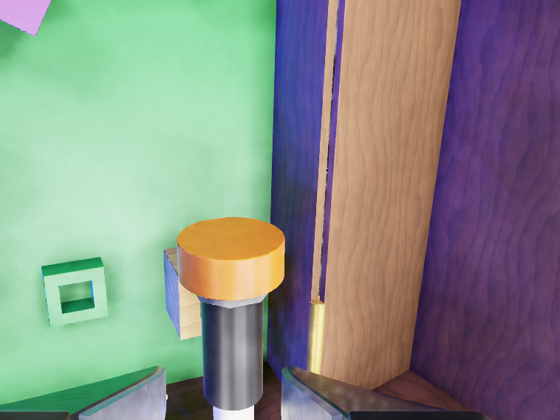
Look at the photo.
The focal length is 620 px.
Depth to the point at 425,190, please. roughly 0.226 m
Depth estimate for the black cylinder at 222,325, please. roughly 0.188 m
how far away is the cap at 255,260 from the camera in this shot roughly 0.176 m
How far is the point at 453,15 from where the picture was taken? roughly 0.203 m
Less than 0.1 m from the camera: is that where the point at 172,417 is? Yes or no? no
What's the range from the camera to the point at 162,170? roughly 0.210 m
When you look at this photo, can you tell me which of the two, the point at 43,175 or the point at 371,291, is positioned farther away from the camera that took it? the point at 371,291
For the log: distance between the black cylinder at 222,325 and the cap at 255,260? roughly 0.027 m
